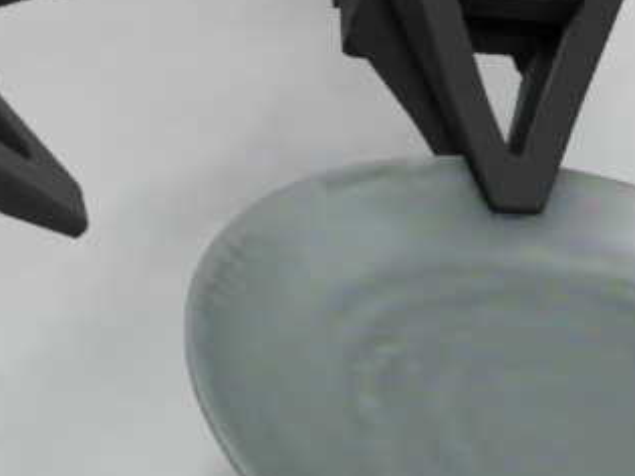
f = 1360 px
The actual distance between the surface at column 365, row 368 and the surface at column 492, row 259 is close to 64 mm.
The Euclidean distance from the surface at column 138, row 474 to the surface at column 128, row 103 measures 218 mm.
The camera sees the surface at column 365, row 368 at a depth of 311 mm.
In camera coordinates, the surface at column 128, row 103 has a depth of 551 mm.
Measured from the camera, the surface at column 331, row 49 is 627 mm away.
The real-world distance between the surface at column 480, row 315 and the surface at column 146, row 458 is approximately 105 mm.
